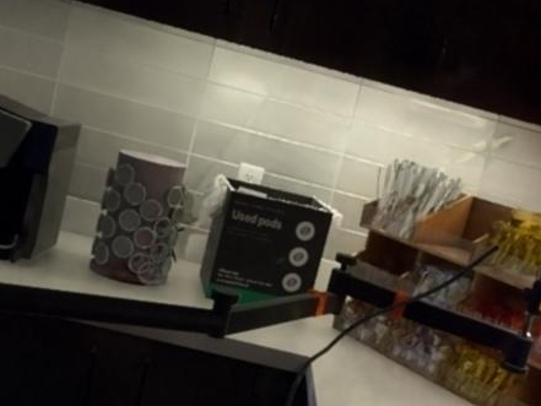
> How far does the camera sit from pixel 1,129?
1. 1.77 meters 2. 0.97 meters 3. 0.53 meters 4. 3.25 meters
1
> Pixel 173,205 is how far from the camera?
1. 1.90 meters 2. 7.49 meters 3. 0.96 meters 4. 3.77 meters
1
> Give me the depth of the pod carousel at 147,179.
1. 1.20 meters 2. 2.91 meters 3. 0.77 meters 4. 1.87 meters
4
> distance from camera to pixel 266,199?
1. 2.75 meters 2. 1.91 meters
2
